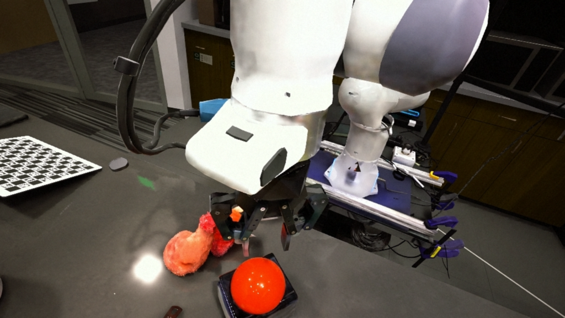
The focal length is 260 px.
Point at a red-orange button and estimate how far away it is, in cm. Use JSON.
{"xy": [239, 290], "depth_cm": 39.7}
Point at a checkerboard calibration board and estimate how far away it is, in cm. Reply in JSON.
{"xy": [20, 171], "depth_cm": 60.6}
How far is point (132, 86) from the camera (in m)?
0.16
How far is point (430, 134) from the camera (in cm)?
112.2
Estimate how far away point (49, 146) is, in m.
0.75
